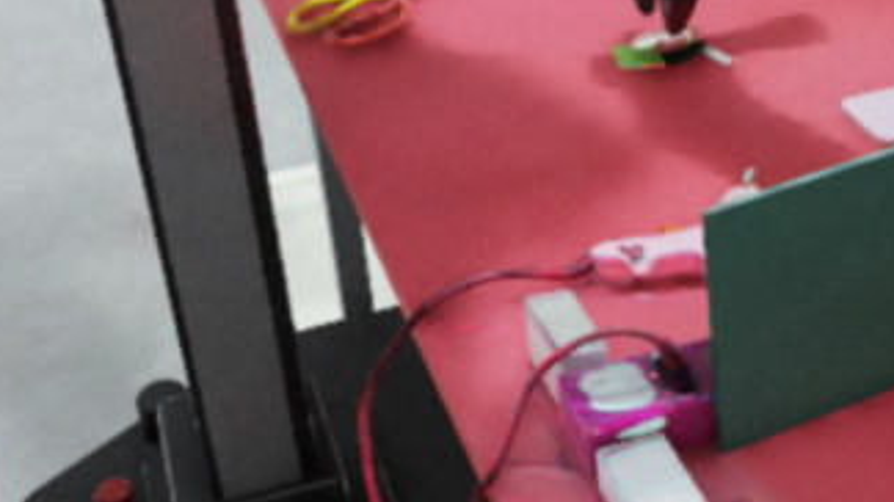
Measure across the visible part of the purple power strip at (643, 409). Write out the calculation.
Actual span ≈ 8.7 cm
Endpoints: (563, 430), (714, 392)
Span in pixels = √((714 - 563)² + (430 - 392)²) = 156 px
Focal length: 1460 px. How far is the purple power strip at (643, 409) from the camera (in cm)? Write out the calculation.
Depth = focal length × actual span / span in pixels = 1460 × 8.7 / 156 = 81.4 cm
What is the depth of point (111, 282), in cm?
227.5
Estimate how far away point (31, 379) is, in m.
2.079
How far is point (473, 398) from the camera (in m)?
0.863
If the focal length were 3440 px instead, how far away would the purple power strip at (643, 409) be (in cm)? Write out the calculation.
Depth = focal length × actual span / span in pixels = 3440 × 8.7 / 156 = 191.8 cm
